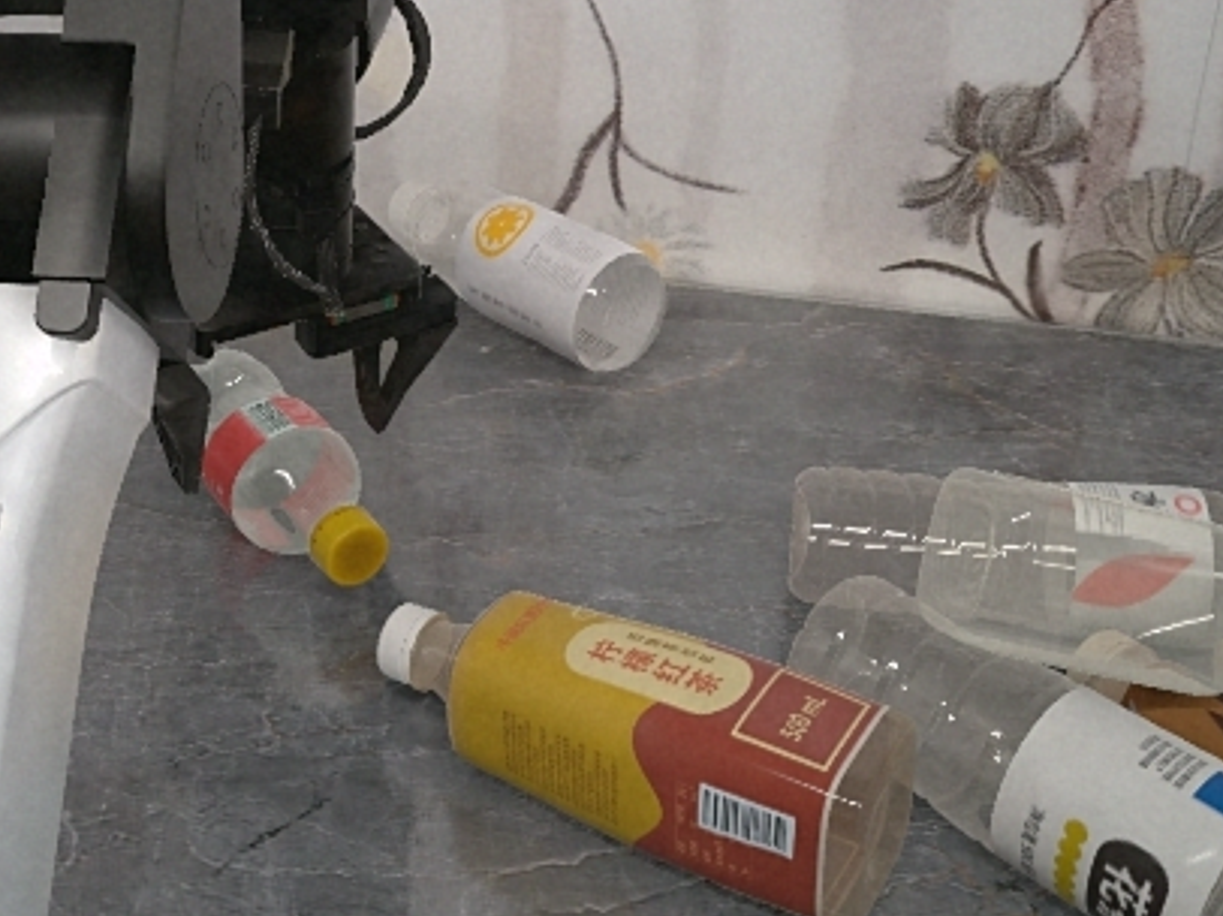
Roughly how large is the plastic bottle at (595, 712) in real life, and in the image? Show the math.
True size: about 18.4 cm
Edge pixels: (415, 640), (906, 837)
Size in the image = sqrt((906 - 415)^2 + (837 - 640)^2) = 529 px
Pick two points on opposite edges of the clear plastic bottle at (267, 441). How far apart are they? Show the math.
True size: about 5.8 cm
Edge pixels: (214, 495), (305, 404)
Size in the image = sqrt((305 - 214)^2 + (495 - 404)^2) = 129 px
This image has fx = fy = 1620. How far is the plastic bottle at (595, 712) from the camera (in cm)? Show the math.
Depth = focal length * true size / size in the image = 1620 * 18.4 / 529 = 56.3 cm
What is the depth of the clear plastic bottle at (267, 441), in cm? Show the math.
Depth = focal length * true size / size in the image = 1620 * 5.8 / 129 = 72.8 cm
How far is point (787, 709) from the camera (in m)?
0.53
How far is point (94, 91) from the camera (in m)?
0.33
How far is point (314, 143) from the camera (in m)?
0.61
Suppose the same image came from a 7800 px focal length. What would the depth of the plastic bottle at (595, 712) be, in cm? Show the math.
Depth = focal length * true size / size in the image = 7800 * 18.4 / 529 = 271.3 cm
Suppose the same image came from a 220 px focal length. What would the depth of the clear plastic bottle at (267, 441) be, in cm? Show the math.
Depth = focal length * true size / size in the image = 220 * 5.8 / 129 = 9.9 cm
